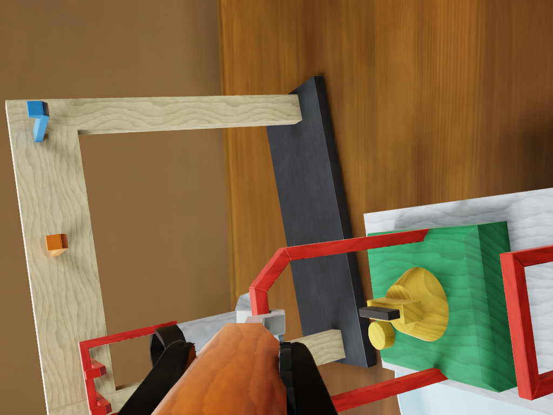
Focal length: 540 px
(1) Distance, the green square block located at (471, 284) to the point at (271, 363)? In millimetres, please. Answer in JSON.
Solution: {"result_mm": 136}
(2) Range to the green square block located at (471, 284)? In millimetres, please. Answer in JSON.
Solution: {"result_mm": 208}
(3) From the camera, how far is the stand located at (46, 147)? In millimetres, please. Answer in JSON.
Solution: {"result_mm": 388}
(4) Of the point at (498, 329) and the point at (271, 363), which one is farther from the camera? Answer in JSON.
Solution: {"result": "point at (498, 329)"}
